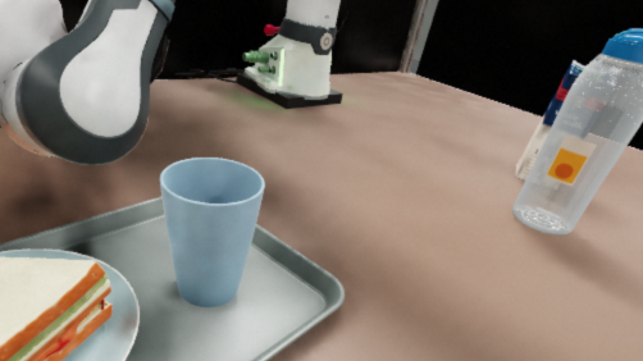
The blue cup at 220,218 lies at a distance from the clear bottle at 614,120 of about 0.483m.
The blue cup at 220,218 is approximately 0.067m in width.
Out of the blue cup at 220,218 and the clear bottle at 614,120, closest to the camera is the blue cup.
